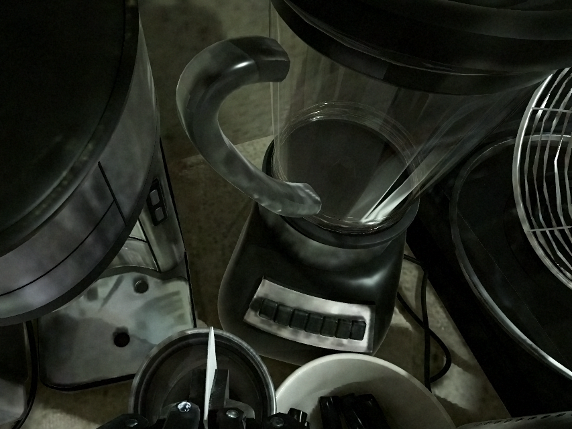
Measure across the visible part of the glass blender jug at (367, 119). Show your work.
Physical size ≈ 13.2 cm
Opposite edges: (268, 27), (436, 183)
Size in pixels = √((436 − 268)² + (183 − 27)²) = 229 px
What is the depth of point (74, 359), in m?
0.396
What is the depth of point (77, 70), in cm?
16.7
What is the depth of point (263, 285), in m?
0.357
